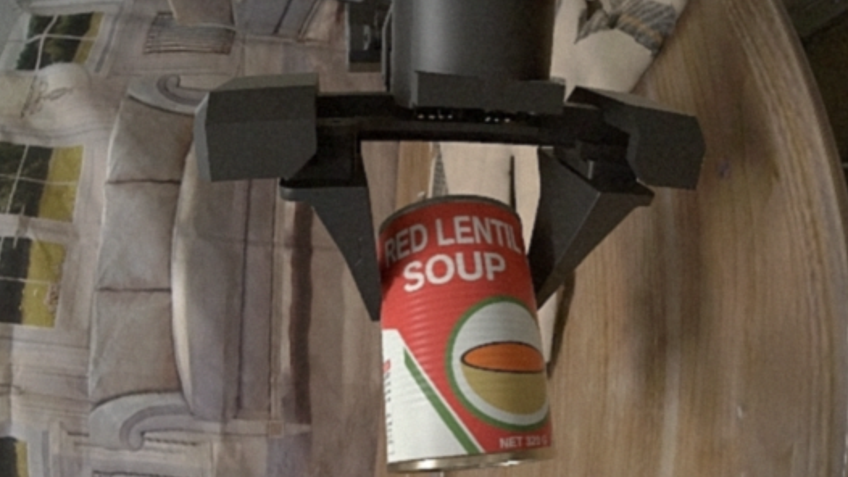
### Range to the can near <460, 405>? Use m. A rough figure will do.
Somewhere near 0.15 meters.

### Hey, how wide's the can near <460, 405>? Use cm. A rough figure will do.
About 6 centimeters, judging by the image.

